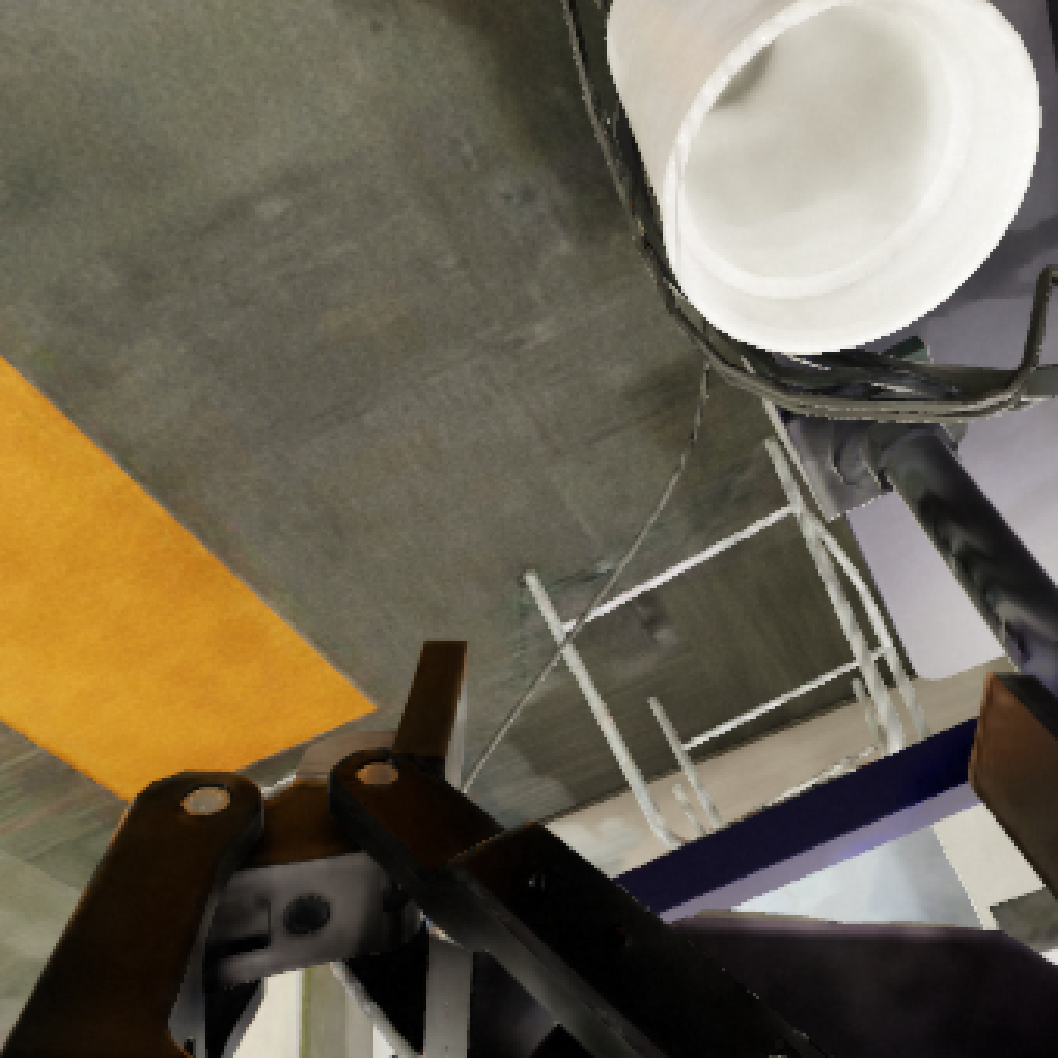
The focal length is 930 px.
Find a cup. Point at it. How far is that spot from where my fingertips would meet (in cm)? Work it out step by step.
Where the fingertips would meet: pixel (712, 677), depth: about 16.9 cm
Cup: pixel (788, 238), depth: about 27.7 cm
Ahead = object depth - fingertip depth = 27.7 - 16.9 = 10.8 cm
Right of the fingertips: about 4.3 cm
Down from the fingertips: about -10.7 cm
Distance = sqrt(ahead^2 + right^2 + down^2) = sqrt(10.8^2 + 4.3^2 + (-10.7)^2) = 15.8 cm
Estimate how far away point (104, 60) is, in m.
1.083
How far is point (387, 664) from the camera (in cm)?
179.4
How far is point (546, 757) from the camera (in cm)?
205.3
